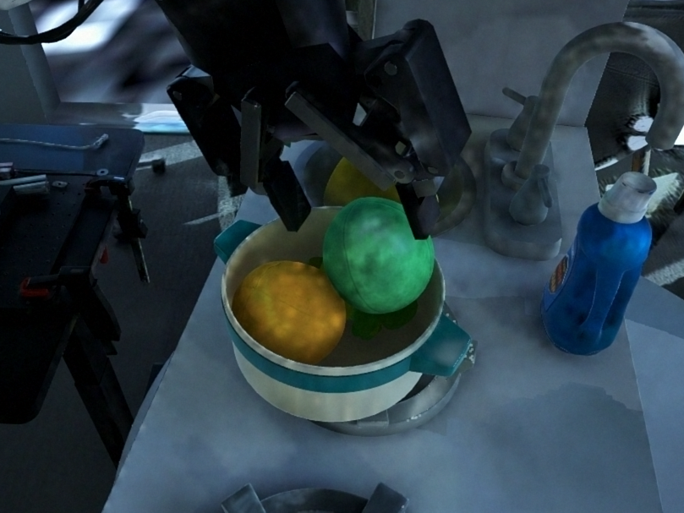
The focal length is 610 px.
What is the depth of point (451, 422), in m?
0.373
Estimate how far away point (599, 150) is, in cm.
186.9
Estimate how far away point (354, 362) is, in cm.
36.9
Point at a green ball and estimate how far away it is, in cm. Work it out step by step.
Pixel: (381, 240)
Endpoints: (337, 214), (415, 299)
Size in the image = √((415 - 337)² + (299 - 214)²) = 115 px
Physical size ≈ 6.3 cm
Depth = focal length × physical size / size in the image = 610 × 6.3 / 115 = 33.4 cm
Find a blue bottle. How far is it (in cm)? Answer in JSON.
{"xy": [616, 256], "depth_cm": 34.7}
